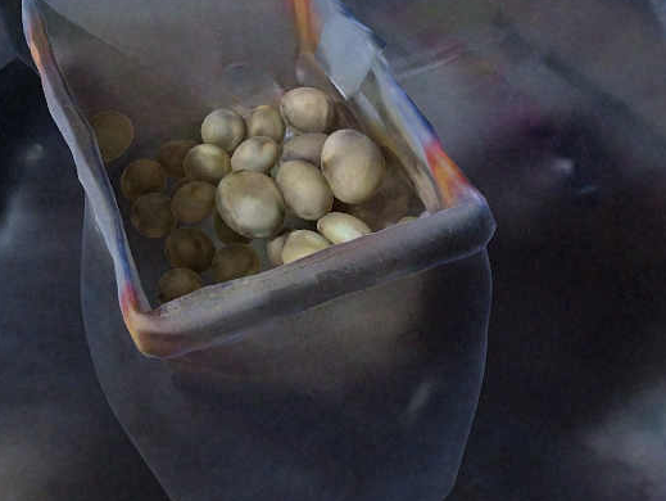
distance from camera to the loose potato @ (295,183)	59.5 cm
range to pixel (173,294)	58.7 cm
pixel (358,491) observed depth	66.8 cm
